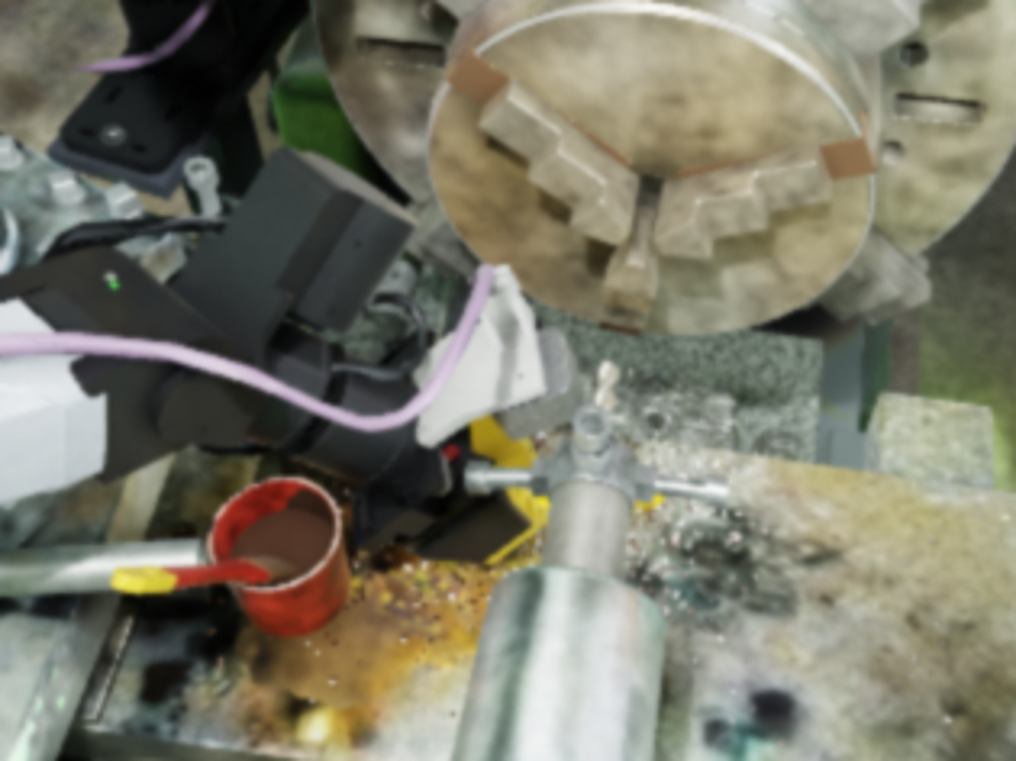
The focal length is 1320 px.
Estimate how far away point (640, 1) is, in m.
0.58
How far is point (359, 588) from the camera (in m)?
0.68
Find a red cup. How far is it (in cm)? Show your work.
Position in the image: (308, 520)
Endpoints: (245, 488), (331, 622)
Size in pixels = √((331 − 245)² + (622 − 488)²) = 159 px
Real size ≈ 8.0 cm
Depth = focal length × real size ÷ size in pixels = 1320 × 8.0 ÷ 159 = 66.4 cm
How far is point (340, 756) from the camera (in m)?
0.63
